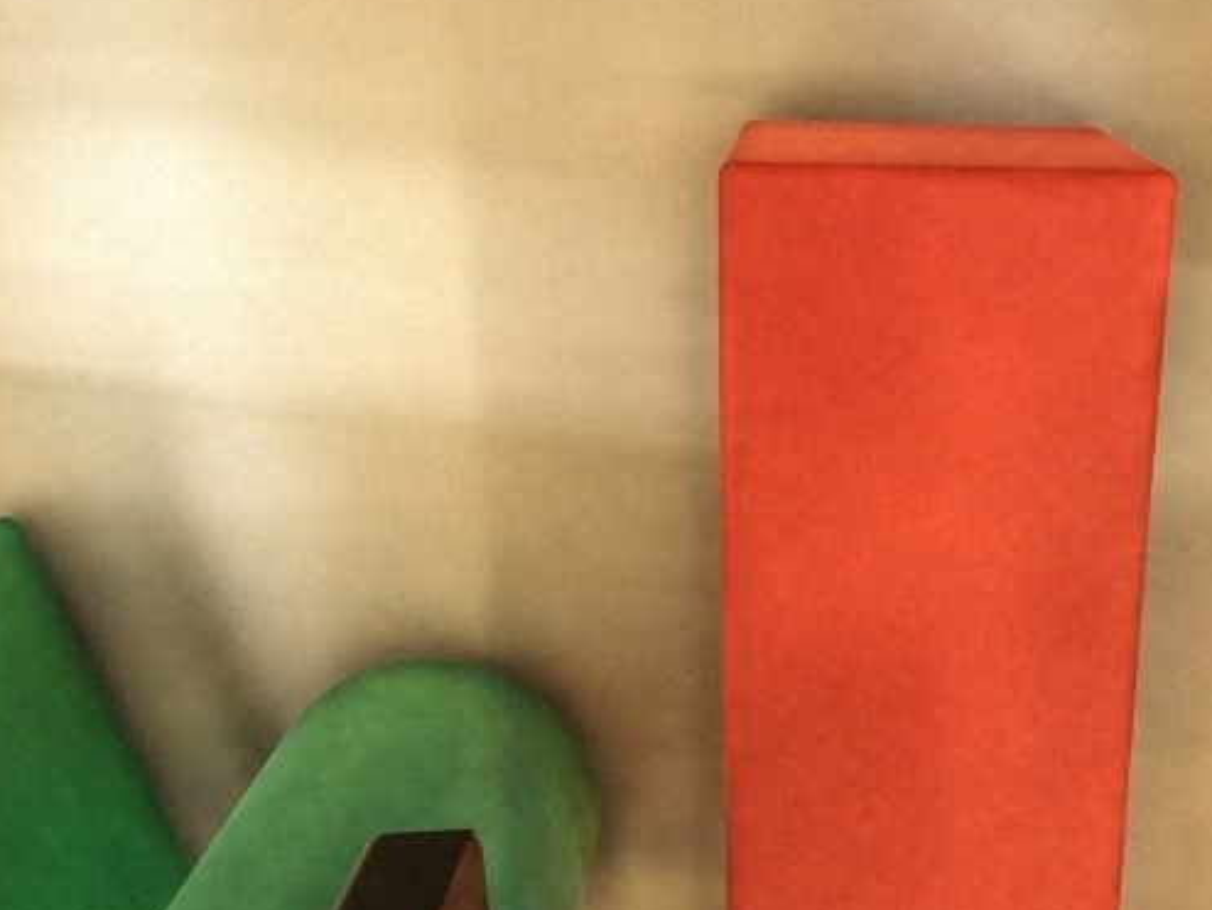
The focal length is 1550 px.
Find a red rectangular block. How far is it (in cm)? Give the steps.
Location: (1004, 369)
Edges: (721, 659), (1138, 659)
Apparent span = 1138 - 721 = 417 px
Real span ~ 3.6 cm
Distance = focal length * real span / apparent span = 1550 * 3.6 / 417 = 13.4 cm
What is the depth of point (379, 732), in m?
0.156
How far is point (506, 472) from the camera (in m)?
0.166
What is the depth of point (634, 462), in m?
0.166
